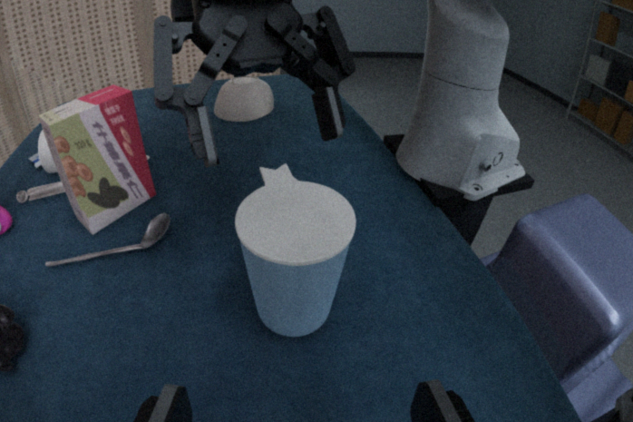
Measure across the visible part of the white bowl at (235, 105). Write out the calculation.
Actual size ≈ 10.8 cm
Edges: (216, 98), (273, 98)
Size in the image = 273 − 216 = 57 px
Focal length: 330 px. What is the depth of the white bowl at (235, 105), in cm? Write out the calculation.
Distance = focal length × actual size / size in the image = 330 × 10.8 / 57 = 62.5 cm
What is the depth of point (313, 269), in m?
0.19
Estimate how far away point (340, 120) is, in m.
0.23
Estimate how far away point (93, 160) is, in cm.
31.6
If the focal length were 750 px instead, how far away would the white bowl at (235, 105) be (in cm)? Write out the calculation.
Distance = focal length × actual size / size in the image = 750 × 10.8 / 57 = 142.1 cm
